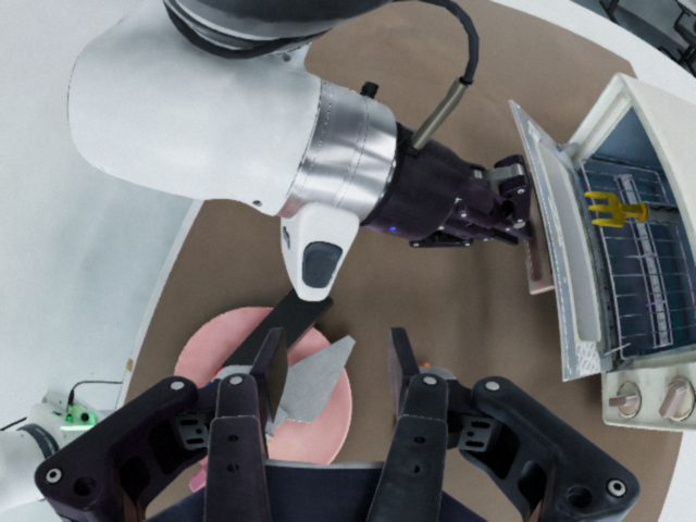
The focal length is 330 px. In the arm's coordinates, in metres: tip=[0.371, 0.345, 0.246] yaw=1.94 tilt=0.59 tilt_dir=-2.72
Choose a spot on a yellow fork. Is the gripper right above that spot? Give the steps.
Yellow fork: at (631, 211)
Spot straight below the gripper: (350, 364)
Error right in the image ≈ 0.343 m
Error up in the image ≈ 0.143 m
Image right, in the arm's axes = (cos(yaw), sin(yaw)) = (cos(1.94), sin(1.94)) = (-0.361, 0.933)
Image up, in the arm's axes = (-sin(yaw), cos(yaw)) = (-0.933, -0.361)
Move = error right × image right + error up × image up = 0.343 × (-0.361, 0.933) + 0.143 × (-0.933, -0.361) = (-0.257, 0.268) m
Goal = tip + move = (0.371, 0.345) + (-0.257, 0.268) = (0.114, 0.613) m
Length of the move = √((-0.257)² + 0.268²) = 0.371 m
Lined up (within 0.02 m)? 0.371 ≥ 0.02, so no
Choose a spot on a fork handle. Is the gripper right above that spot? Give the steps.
Fork handle: at (659, 210)
Spot straight below the gripper: (350, 364)
Error right in the image ≈ 0.392 m
Error up in the image ≈ 0.141 m
Image right, in the arm's axes = (cos(yaw), sin(yaw)) = (cos(1.94), sin(1.94)) = (-0.361, 0.933)
Image up, in the arm's axes = (-sin(yaw), cos(yaw)) = (-0.933, -0.361)
Move = error right × image right + error up × image up = 0.392 × (-0.361, 0.933) + 0.141 × (-0.933, -0.361) = (-0.273, 0.315) m
Goal = tip + move = (0.371, 0.345) + (-0.273, 0.315) = (0.098, 0.660) m
Length of the move = √((-0.273)² + 0.315²) = 0.417 m
Lined up (within 0.02 m)? 0.417 ≥ 0.02, so no
